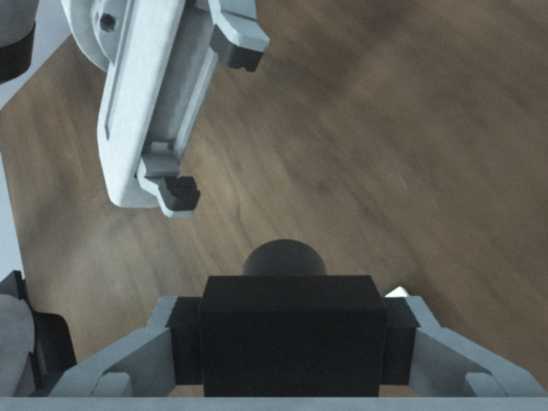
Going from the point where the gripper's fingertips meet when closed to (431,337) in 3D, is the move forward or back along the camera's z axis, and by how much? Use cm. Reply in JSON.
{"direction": "back", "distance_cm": 2.5}

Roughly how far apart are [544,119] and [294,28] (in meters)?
0.266

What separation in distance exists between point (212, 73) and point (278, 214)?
196 mm

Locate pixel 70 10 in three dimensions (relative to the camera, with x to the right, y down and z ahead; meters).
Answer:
(-0.118, -0.113, 0.232)

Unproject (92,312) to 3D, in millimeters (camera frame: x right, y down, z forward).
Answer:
(-214, 126, 471)

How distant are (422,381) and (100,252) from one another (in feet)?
1.529

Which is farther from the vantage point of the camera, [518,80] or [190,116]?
[518,80]

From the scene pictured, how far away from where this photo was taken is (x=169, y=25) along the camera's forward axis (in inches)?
7.37

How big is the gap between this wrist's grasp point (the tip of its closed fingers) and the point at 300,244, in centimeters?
4.3

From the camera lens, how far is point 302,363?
98 mm

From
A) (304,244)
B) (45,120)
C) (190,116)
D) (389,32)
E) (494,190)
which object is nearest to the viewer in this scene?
(304,244)

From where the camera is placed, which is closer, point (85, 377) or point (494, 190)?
point (85, 377)

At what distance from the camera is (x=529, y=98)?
31.6 cm

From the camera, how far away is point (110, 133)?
26.0 cm

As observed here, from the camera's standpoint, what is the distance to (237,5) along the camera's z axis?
0.550ft

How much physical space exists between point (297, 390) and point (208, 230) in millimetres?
333

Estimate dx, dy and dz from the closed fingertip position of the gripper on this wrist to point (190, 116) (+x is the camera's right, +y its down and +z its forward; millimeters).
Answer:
(-53, -84, 113)

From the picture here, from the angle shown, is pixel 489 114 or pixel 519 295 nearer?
pixel 519 295

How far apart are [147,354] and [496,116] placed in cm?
33.0

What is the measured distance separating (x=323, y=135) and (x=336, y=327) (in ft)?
1.032

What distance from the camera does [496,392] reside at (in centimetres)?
7.6

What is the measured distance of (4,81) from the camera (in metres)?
0.300

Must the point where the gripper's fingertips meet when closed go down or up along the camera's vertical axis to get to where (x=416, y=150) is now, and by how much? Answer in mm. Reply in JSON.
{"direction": "up", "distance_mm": 80}

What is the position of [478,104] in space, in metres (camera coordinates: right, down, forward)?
(0.170, -0.084, 0.333)

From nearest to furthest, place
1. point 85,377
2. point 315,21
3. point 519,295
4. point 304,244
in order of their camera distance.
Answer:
point 85,377, point 304,244, point 519,295, point 315,21

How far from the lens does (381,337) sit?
9.6cm

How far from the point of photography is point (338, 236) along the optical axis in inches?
14.06
